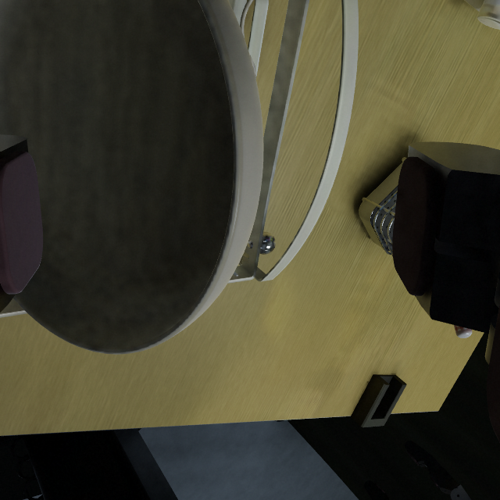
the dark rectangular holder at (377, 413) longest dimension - 3.4 in
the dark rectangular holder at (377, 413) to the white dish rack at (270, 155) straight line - 21.1 in
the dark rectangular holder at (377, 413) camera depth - 32.0 in
